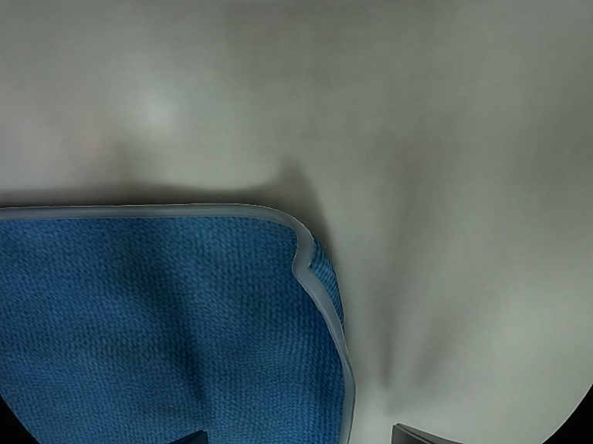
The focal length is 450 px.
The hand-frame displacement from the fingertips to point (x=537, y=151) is 6.3cm to the right, 9.6cm up and 0.9cm forward.
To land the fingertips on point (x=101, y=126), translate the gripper 5.4cm to the left, 10.1cm up and 1.6cm forward.
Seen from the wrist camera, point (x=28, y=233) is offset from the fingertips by 8.1cm to the left.
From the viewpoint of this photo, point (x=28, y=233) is 13.4cm away.
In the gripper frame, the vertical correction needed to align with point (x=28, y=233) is 7.0cm up.
